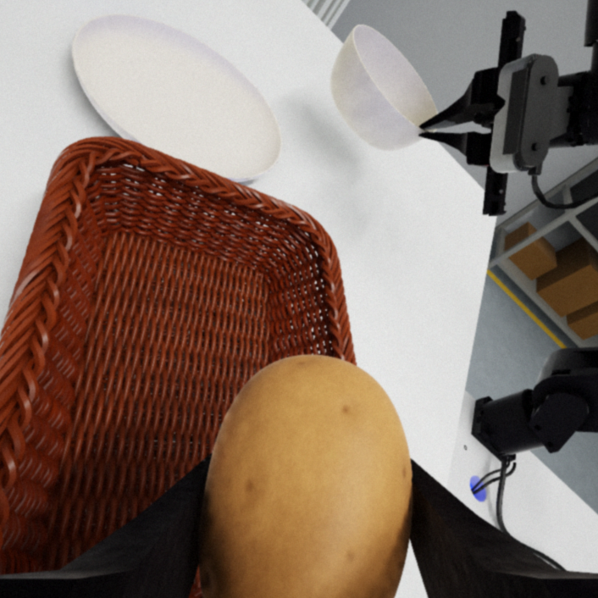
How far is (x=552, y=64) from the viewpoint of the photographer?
0.30 metres

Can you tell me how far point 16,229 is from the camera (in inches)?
11.04

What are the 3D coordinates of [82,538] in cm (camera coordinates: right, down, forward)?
(-10.8, 12.0, 21.2)

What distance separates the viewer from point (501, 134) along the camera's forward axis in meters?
0.32

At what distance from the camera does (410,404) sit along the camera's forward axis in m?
0.41

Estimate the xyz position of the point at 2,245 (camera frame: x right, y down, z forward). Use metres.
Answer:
(-0.187, -0.034, 0.271)

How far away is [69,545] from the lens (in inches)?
8.22

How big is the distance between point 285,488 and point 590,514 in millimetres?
601

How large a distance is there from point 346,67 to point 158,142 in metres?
0.20

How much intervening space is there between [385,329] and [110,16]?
1.322 feet

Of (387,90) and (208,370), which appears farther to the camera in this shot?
(387,90)

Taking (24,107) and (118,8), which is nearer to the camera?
(24,107)

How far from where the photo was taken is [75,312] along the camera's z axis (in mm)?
242

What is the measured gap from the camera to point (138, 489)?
23.5 cm

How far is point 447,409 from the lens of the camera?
0.44 m

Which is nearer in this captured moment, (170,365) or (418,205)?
(170,365)

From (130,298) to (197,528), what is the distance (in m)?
0.20
